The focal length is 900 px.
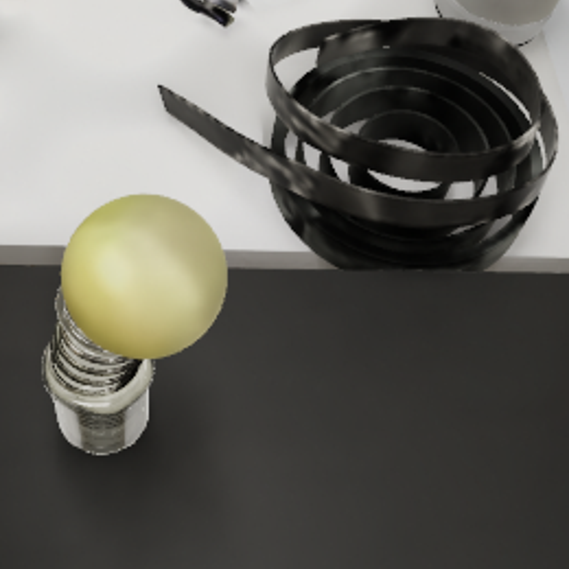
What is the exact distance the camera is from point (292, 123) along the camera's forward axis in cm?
59.9

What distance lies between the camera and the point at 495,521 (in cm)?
51.2

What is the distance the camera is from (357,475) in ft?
1.694

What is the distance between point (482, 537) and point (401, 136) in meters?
0.314

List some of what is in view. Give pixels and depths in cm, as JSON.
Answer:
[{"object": "black strap roll", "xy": [434, 110], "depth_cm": 68.5}]

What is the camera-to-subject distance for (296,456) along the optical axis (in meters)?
0.518

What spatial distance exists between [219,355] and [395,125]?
24.0 centimetres

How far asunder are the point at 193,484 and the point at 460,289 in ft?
0.726

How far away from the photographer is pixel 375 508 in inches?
19.97

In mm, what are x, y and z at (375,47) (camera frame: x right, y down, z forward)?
(69, -178, 684)

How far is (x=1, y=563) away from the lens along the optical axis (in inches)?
18.32

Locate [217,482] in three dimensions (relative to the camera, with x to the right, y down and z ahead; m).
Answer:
(-0.038, 0.112, 0.504)

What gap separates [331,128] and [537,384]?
208 millimetres

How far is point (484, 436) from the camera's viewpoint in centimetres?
54.0

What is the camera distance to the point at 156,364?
0.538m
